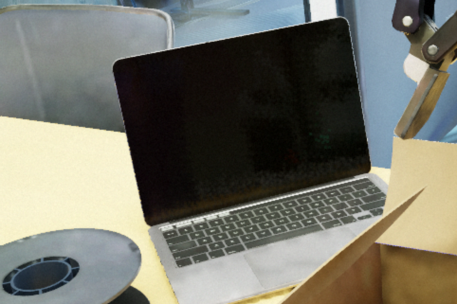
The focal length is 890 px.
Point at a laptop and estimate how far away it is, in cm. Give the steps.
Pixel: (258, 139)
Edges: (137, 191), (366, 135)
Span in pixels = sqrt((366 - 137)**2 + (191 - 135)**2) = 236 px
Actual span ~ 30.3 cm
Distance from the camera = focal length * actual span / span in pixels = 890 * 30.3 / 236 = 114.3 cm
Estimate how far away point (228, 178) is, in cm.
110.9
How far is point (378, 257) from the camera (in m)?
0.552
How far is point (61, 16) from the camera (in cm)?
163.8
